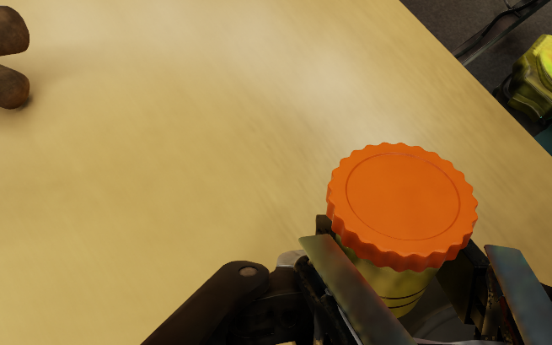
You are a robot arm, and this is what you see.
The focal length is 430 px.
**Question:** When you look at this photo, can you tell me which of the two, the spot at pixel (199, 51) or the spot at pixel (415, 244), is positioned farther away from the camera that took it?
**Answer:** spot at pixel (199, 51)

**Question:** Depth estimate for the spot at pixel (549, 179), please. In centimetres, please. Digits only.
**Answer:** 30.6

**Question:** Quick one: the spot at pixel (66, 61) nearer the lens than the spot at pixel (362, 231)?
**Answer:** no

